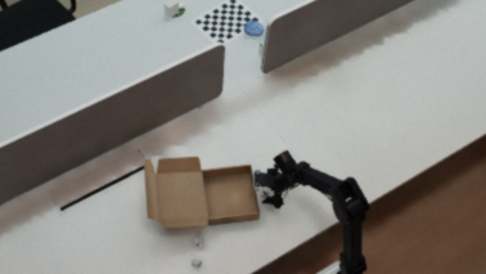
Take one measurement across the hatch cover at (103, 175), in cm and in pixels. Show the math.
True size ≈ 36.6 cm
Edges: (56, 199), (142, 156)
Apparent size = √((142 - 56)² + (199 - 156)²) = 96 px
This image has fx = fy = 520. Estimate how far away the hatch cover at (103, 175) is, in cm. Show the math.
Distance = focal length × true size / apparent size = 520 × 36.6 / 96 = 198.2 cm
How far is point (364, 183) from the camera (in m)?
1.971
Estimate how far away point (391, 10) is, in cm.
236.2
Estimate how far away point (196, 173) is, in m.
1.935
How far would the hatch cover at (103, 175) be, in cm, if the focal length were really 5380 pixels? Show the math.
Distance = focal length × true size / apparent size = 5380 × 36.6 / 96 = 2051.1 cm
